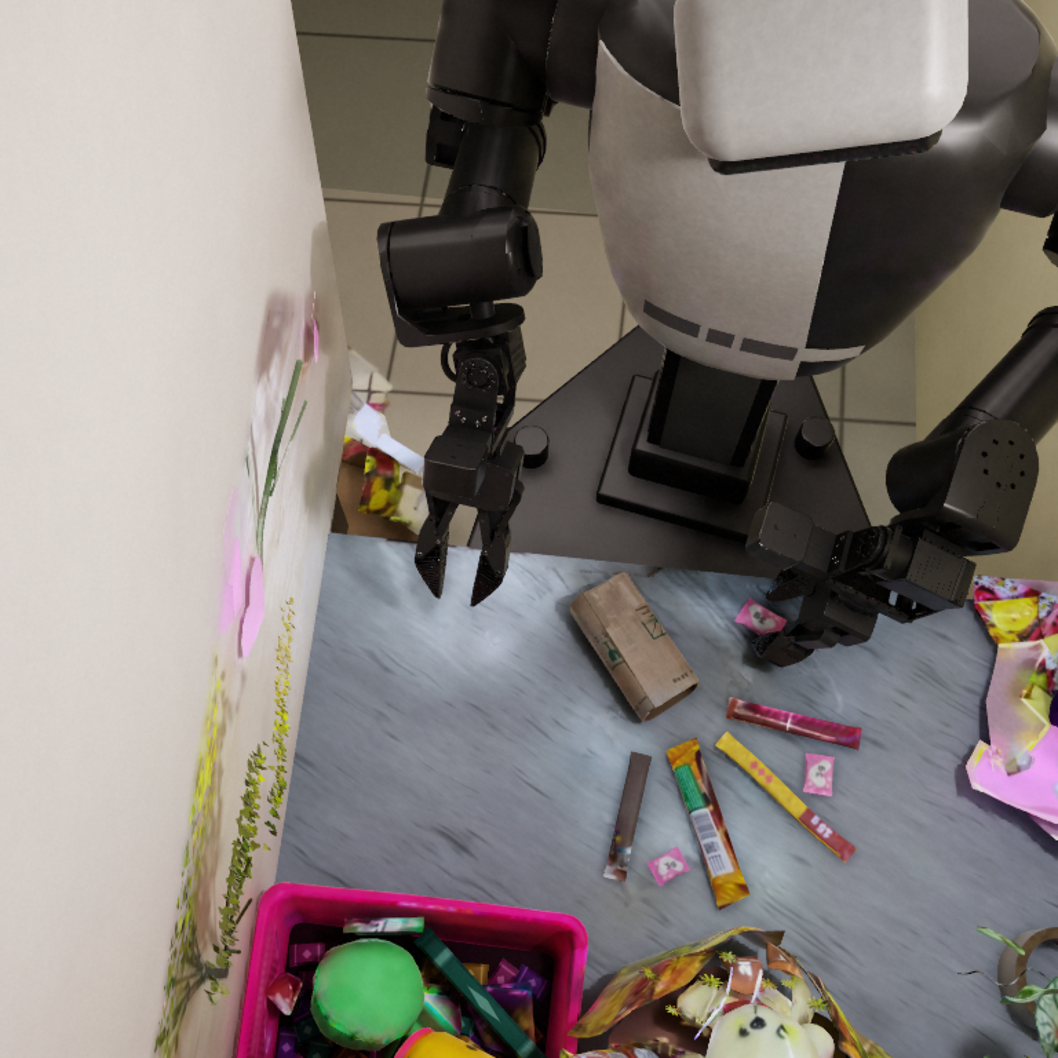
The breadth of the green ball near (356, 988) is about 9.8 cm.
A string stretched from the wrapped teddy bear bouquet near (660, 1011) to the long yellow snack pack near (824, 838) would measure 26.1 cm.
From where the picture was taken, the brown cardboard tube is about 119.1 cm away.
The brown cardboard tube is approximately 7.1 cm in width.
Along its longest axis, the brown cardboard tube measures 14.7 cm.
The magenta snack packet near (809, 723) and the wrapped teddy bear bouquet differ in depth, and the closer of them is the wrapped teddy bear bouquet.
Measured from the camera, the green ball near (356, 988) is 104.4 cm away.
